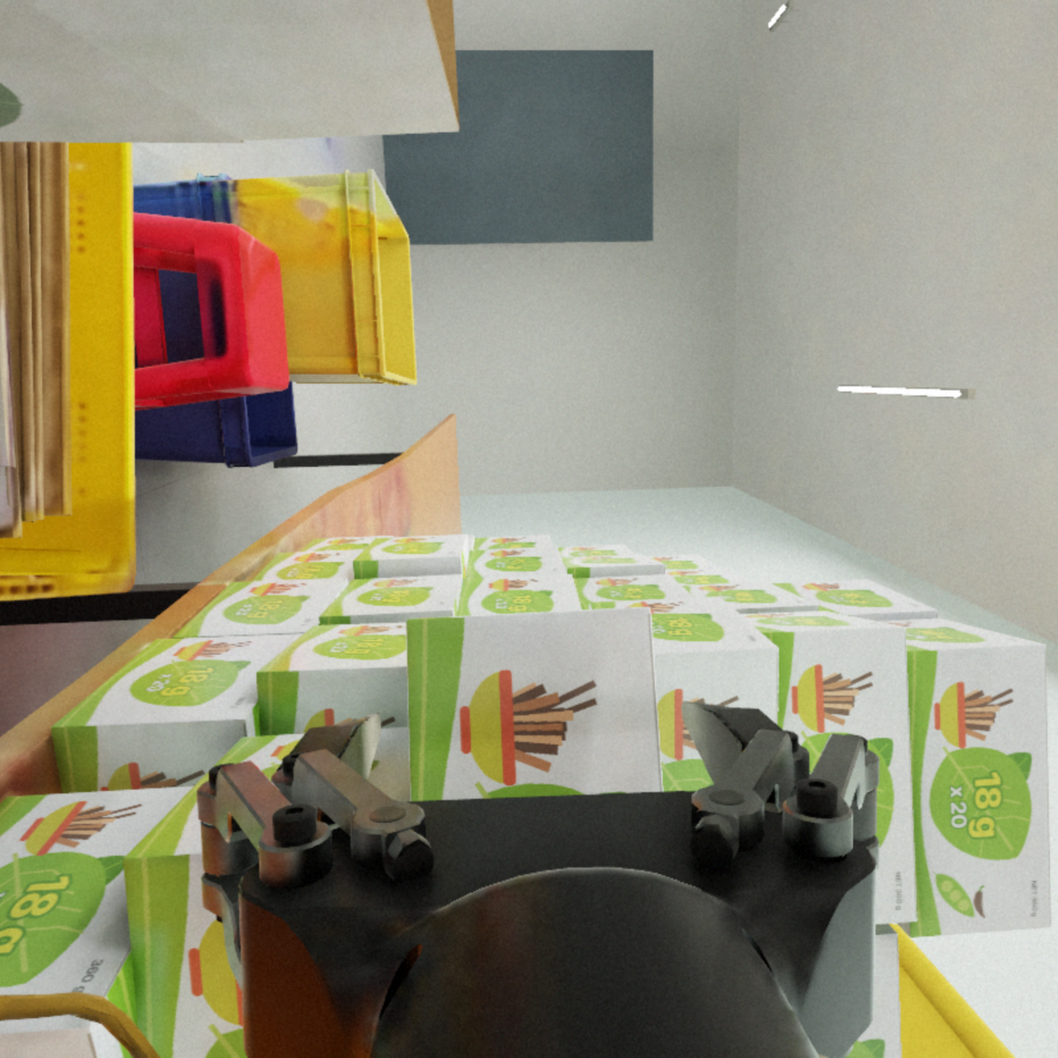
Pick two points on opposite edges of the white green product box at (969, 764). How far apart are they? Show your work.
Real size ≈ 14.9 cm
Edge pixels: (962, 624), (979, 932)
Apparent size = √((979 - 962)² + (932 - 624)²) = 308 px
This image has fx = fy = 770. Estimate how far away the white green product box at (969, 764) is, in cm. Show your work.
Depth = focal length × real size / apparent size = 770 × 14.9 / 308 = 37.2 cm
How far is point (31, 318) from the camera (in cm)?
45.5
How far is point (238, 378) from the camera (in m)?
1.216
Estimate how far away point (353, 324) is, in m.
1.505
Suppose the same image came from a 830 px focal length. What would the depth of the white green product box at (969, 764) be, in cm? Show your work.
Depth = focal length × real size / apparent size = 830 × 14.9 / 308 = 40.2 cm
